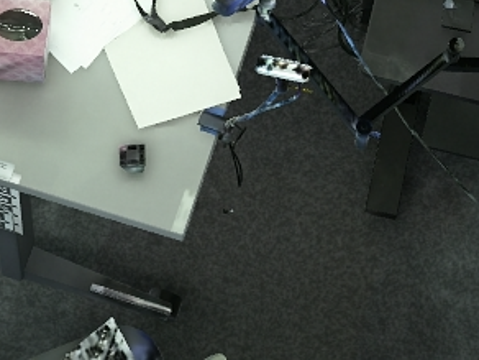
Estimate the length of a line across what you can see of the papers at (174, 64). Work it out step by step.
Physical span ≈ 20.9 cm
Endpoints: (120, 87), (221, 45)
Apparent span = √((221 − 120)² + (87 − 45)²) = 109 px
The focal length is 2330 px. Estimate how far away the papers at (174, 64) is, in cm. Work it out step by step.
Depth = focal length × physical span / apparent span = 2330 × 20.9 / 109 = 446.8 cm
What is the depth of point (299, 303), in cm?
501.6
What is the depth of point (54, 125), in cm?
435.8
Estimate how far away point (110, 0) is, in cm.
445.9
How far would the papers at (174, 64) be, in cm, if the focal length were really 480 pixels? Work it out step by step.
Depth = focal length × physical span / apparent span = 480 × 20.9 / 109 = 92.0 cm
